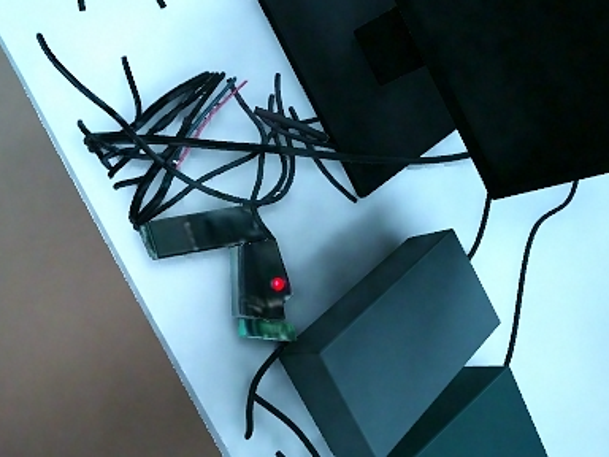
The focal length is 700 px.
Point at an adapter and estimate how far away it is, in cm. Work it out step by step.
Position in the image: (240, 230)
Edge pixels: (199, 212), (205, 250)
Size in the image = sqrt((205 - 199)**2 + (250 - 212)**2) = 38 px
True size ~ 2.9 cm
Depth = focal length * true size / size in the image = 700 * 2.9 / 38 = 53.4 cm
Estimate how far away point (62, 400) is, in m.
0.465
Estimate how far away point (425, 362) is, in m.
0.579
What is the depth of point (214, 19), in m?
0.594
